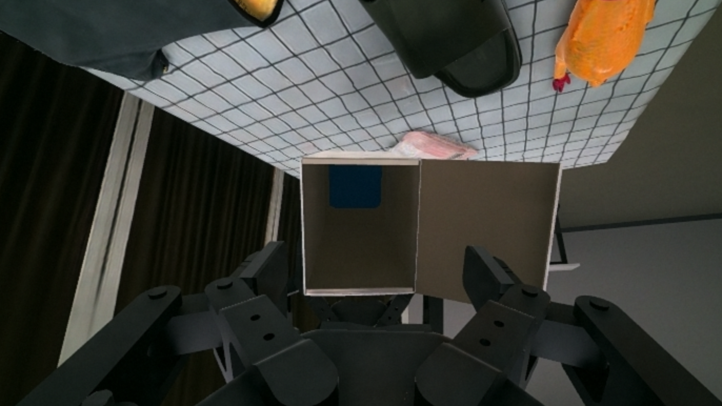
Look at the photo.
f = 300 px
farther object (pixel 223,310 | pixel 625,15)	pixel 625,15
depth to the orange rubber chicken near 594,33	28.2 centimeters
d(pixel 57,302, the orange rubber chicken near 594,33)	81.9 centimeters
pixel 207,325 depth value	9.8 centimeters
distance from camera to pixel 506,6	30.9 centimeters
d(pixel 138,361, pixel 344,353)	5.2 centimeters
